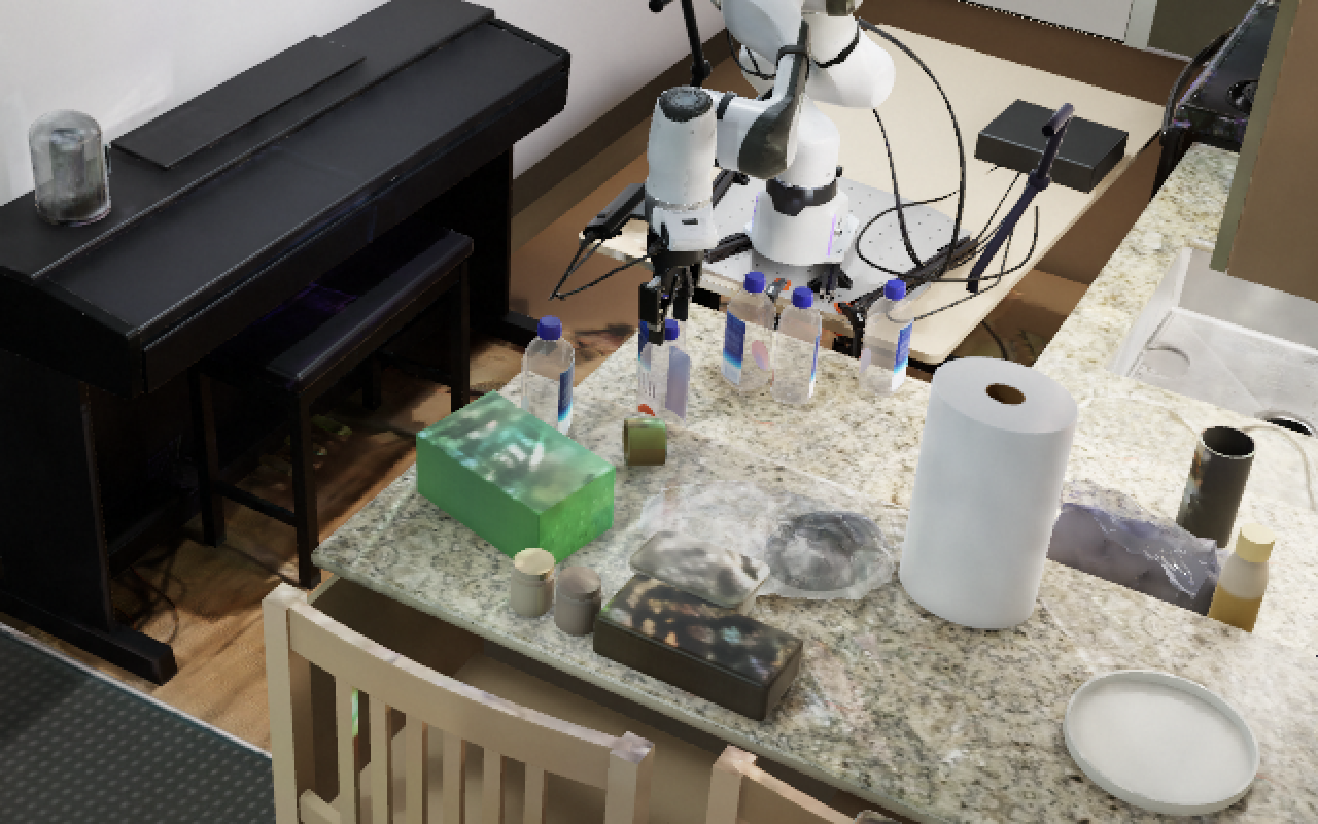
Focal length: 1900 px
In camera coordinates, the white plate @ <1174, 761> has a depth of 6.8 ft.
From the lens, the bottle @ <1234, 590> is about 7.5 ft away.
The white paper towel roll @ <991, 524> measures 0.5 ft across.
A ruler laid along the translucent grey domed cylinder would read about 0.6 ft.
